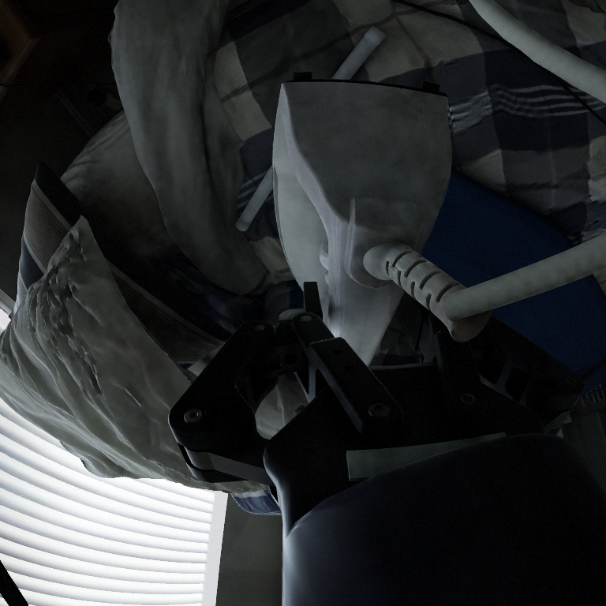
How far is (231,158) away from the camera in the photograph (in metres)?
0.400

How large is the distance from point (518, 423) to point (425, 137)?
0.115 metres

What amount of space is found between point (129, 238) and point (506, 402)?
0.623m

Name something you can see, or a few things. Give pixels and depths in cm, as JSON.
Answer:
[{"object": "white iron cord", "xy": [544, 275], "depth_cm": 4.7}, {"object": "black cord", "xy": [590, 110], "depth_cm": 24.3}, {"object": "folded fabric", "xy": [156, 59], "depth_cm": 28.8}]

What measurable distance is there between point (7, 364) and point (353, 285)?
2.060ft

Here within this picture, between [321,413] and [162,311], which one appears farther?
[162,311]

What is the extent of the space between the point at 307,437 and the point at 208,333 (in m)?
0.457

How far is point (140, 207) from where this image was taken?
18.86 inches

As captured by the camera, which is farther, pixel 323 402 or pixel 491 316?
pixel 491 316

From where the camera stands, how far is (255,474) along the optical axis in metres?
0.075

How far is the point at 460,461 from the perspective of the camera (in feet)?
0.126

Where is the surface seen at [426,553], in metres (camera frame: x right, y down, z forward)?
(0.016, 0.032, 0.029)

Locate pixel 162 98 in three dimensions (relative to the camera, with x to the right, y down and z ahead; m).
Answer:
(-0.184, -0.267, 0.321)

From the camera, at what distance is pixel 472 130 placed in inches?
13.23

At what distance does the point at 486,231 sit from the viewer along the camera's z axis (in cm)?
42.7

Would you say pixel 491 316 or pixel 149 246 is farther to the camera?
pixel 149 246

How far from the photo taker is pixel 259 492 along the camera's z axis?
68.0cm

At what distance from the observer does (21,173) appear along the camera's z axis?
0.610 m
